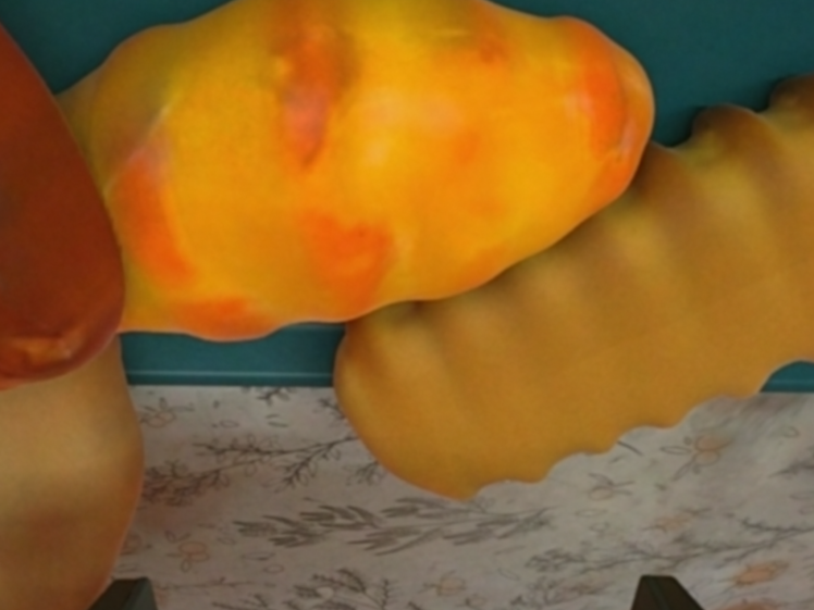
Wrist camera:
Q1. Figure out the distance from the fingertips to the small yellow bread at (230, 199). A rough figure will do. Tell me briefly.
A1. I'd put it at 7 cm.

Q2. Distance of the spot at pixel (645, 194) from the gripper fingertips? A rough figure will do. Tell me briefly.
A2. 9 cm.

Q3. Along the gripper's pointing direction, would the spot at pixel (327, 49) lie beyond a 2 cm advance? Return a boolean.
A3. true

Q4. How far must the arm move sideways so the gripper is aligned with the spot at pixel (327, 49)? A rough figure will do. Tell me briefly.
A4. 1 cm left, more or less.

